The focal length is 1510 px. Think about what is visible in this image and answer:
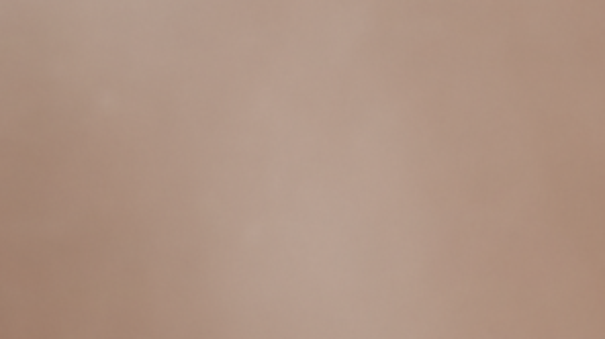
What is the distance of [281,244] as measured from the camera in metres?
0.406

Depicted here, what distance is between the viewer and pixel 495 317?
1.242ft

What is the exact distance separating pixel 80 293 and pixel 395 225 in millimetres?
85

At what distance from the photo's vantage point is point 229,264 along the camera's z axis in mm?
400

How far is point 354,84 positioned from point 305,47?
2.7 cm

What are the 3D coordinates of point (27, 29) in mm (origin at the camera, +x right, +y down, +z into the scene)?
(-88, -45, 500)

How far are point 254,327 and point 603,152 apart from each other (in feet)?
0.399

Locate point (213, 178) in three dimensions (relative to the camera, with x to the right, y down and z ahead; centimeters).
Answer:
(-2.5, 0.3, 43.1)

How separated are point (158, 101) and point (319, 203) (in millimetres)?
72

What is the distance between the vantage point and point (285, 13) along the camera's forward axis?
0.503 meters

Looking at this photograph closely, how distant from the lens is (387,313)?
382 mm

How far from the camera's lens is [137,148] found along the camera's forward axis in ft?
1.458

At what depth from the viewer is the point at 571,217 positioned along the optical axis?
1.345 ft

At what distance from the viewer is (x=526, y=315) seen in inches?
14.90

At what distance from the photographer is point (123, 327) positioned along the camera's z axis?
38.2 centimetres

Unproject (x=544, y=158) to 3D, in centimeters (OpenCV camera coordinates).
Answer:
(7.0, -0.3, 43.2)
